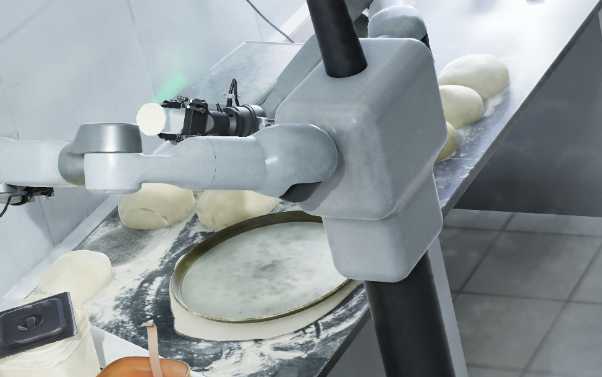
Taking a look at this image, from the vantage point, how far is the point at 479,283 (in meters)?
5.171

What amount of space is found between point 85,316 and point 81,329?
0.031 m

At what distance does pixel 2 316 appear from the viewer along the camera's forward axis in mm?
3446

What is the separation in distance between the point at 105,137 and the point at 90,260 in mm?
1078

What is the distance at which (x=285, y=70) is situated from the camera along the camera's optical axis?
3.807 metres

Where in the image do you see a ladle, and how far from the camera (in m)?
(155, 365), 3.220 m

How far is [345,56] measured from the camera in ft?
10.507

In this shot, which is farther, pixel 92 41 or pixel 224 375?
pixel 92 41

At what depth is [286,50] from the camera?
4.525 m

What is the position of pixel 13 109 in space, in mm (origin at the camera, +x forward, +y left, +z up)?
(3983, 614, 168)

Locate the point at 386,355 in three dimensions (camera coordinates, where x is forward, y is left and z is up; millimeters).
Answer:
(3473, -160, -310)

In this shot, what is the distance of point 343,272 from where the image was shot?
3.350 m

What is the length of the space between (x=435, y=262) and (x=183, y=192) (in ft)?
1.927

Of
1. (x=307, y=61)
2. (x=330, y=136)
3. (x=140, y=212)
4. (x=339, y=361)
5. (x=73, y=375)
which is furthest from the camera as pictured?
(x=339, y=361)

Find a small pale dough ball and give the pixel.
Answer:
(150, 112)

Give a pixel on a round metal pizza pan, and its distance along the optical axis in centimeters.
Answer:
(229, 277), 383.4 centimeters

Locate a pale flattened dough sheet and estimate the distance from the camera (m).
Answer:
(214, 330), 3.672 m

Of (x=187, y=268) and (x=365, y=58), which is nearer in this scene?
(x=365, y=58)

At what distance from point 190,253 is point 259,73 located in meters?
0.668

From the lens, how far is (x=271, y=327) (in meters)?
3.635

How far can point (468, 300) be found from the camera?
201.00 inches
